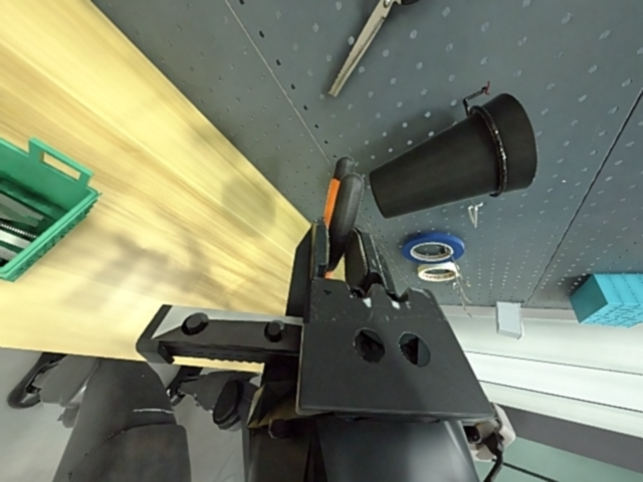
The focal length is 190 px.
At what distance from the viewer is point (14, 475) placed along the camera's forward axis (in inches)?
16.50

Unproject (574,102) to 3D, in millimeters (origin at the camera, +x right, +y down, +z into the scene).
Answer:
(247, -135, 187)

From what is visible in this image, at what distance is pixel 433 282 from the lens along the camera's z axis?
1.909 feet

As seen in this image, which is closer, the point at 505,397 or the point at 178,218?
the point at 178,218

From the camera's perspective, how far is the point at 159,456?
0.637 ft

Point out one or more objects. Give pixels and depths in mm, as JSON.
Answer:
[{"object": "turquoise bin", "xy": [612, 302], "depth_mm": 366}, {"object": "white tape roll", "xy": [442, 276], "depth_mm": 510}, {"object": "black cup", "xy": [460, 150], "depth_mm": 158}, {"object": "green bin", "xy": [17, 179], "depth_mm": 134}, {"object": "scissors", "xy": [352, 60], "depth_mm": 175}, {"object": "blue tape roll", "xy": [453, 246], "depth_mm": 383}]

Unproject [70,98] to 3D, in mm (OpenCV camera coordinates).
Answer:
(-227, -129, 173)

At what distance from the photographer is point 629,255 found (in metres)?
0.337

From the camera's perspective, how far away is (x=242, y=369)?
26.5 cm

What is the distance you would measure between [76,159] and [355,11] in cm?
27.8

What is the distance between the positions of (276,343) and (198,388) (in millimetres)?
750

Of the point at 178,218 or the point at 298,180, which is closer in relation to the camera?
the point at 178,218

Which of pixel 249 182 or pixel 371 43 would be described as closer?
pixel 371 43

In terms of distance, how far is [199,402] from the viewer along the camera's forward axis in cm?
52.0

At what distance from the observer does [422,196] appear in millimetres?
183

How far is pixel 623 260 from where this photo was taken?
350 mm

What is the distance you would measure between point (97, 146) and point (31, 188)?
0.067m

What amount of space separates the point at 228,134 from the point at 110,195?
173mm
